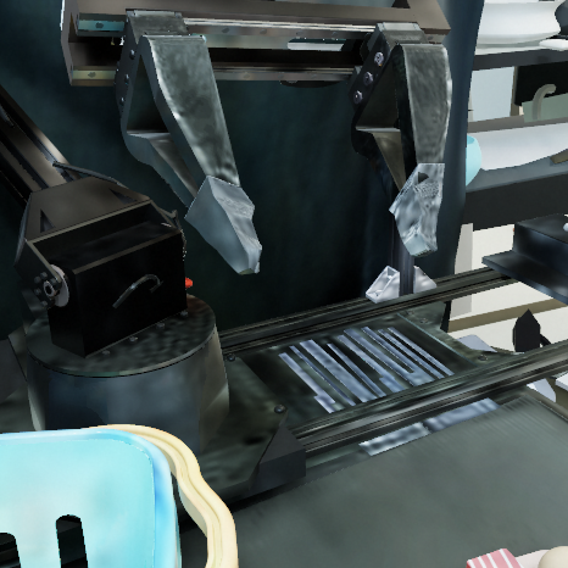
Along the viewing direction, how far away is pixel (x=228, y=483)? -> Approximately 48.0 centimeters
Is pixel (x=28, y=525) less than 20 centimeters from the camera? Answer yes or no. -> No
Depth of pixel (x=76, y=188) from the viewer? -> Approximately 50.7 centimeters
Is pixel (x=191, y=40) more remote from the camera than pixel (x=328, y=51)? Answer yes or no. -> No
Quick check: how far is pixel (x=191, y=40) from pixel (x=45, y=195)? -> Approximately 27.2 centimeters
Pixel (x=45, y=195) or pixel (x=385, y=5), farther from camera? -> Pixel (x=45, y=195)
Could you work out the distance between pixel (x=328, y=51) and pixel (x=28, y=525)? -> Approximately 26.9 centimeters
